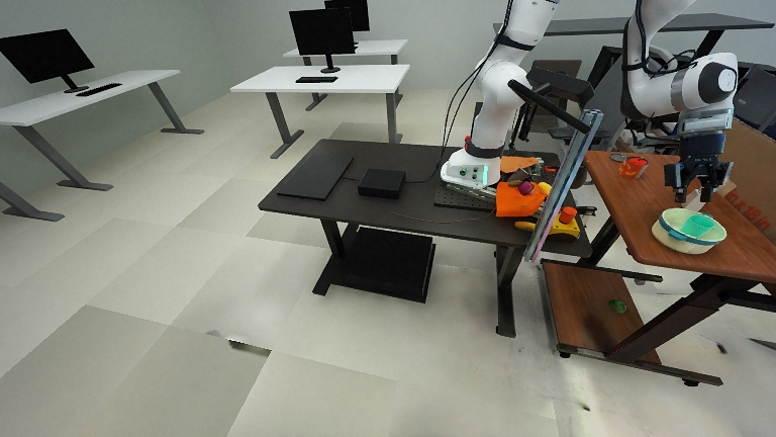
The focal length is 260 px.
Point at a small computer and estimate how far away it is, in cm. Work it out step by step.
Location: (373, 186)
Endpoints: (359, 181), (404, 185)
Size in pixels = sqrt((404 - 359)^2 + (185 - 181)^2) = 45 px
Physical size: about 17.9 cm
Distance = focal length * physical size / size in pixels = 260 * 17.9 / 45 = 103.4 cm
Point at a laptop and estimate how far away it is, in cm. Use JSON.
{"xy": [321, 180], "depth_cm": 112.4}
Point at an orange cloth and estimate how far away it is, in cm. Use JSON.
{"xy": [512, 200], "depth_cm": 85.3}
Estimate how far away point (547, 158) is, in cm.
114.9
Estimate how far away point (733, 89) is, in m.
0.58
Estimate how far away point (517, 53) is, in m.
0.73
